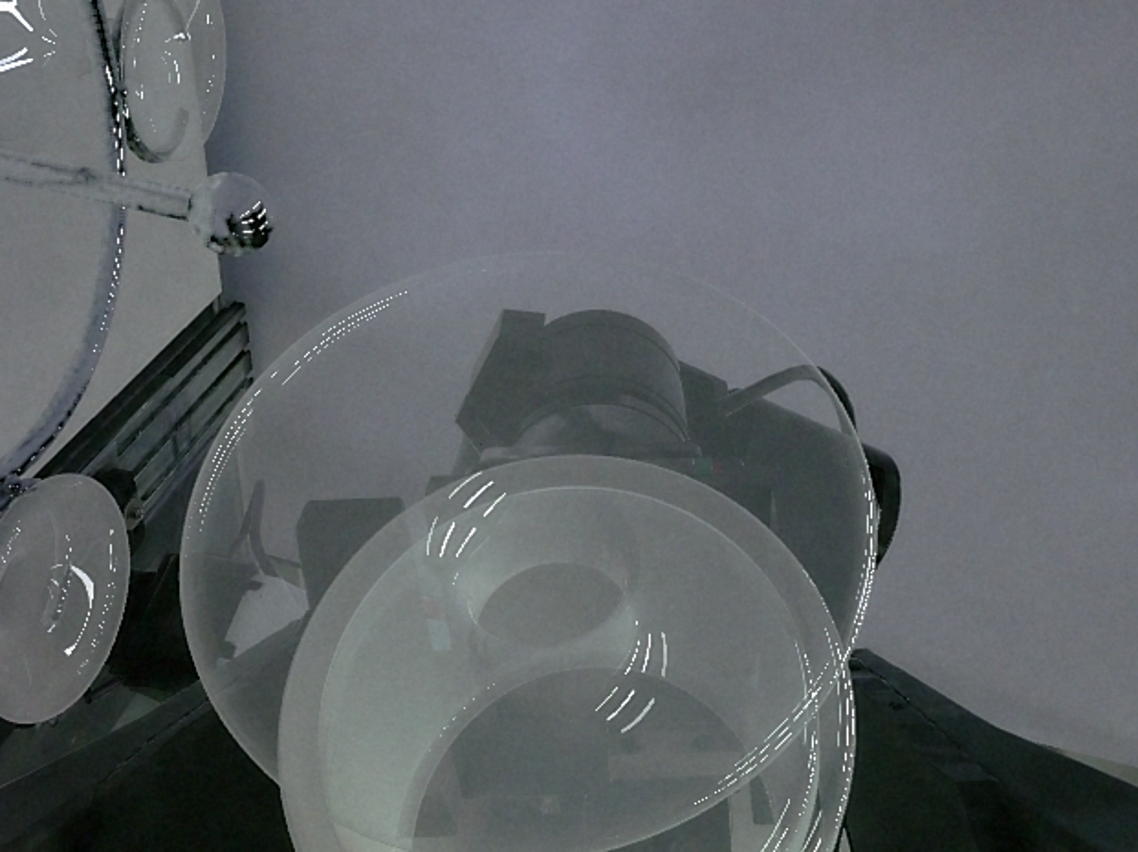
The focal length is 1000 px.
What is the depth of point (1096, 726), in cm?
96.7
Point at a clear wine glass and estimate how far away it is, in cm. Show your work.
Location: (492, 515)
Edges: (181, 550), (875, 550)
Apparent size = 875 - 181 = 694 px
Real size ≈ 5.4 cm
Distance = focal length * real size / apparent size = 1000 * 5.4 / 694 = 7.8 cm
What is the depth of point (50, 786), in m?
0.087
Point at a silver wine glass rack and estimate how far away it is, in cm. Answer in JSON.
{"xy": [226, 224], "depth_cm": 17.3}
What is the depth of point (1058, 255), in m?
0.714
